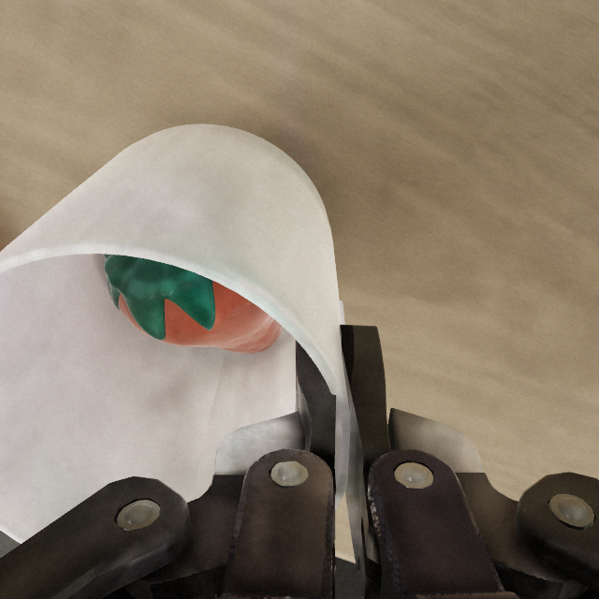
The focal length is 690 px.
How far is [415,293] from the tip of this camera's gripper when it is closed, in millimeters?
104

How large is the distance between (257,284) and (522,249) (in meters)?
0.14

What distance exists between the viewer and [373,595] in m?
0.10

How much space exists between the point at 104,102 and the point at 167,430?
3.95 inches

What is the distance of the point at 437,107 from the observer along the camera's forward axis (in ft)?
0.67

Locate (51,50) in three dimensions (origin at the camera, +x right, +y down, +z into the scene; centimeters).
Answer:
(-7.1, -7.1, 19.8)

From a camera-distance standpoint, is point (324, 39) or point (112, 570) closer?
point (112, 570)

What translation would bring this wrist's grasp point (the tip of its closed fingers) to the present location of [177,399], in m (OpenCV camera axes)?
(-0.039, 0.012, 0.043)

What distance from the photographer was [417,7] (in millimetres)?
192

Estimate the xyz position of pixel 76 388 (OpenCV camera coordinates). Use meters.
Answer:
(-0.053, 0.021, 0.164)

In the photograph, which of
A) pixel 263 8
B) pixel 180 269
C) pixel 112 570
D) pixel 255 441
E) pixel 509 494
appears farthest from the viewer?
pixel 509 494

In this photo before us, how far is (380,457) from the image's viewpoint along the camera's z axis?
0.09 metres

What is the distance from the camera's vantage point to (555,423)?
25.9 centimetres

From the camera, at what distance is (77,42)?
7.75 inches

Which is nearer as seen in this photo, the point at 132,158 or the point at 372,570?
the point at 372,570

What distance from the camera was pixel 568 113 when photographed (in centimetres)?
20.5

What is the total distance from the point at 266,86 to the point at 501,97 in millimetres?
69

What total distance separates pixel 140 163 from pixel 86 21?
7.8cm

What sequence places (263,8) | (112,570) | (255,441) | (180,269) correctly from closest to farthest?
(112,570), (255,441), (180,269), (263,8)

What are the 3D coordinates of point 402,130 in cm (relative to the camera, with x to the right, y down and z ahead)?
(3.1, -5.1, 20.8)

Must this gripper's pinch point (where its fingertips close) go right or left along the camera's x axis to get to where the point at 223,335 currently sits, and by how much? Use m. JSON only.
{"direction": "left", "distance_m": 0.024}

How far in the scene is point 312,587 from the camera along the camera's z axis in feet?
0.25

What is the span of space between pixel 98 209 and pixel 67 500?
0.07 metres

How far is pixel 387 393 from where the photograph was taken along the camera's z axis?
0.25 meters

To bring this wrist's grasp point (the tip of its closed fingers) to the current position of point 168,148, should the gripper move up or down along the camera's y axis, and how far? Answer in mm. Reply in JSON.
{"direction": "up", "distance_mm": 46}

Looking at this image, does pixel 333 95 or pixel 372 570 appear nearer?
pixel 372 570

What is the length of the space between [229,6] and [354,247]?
8.2 centimetres
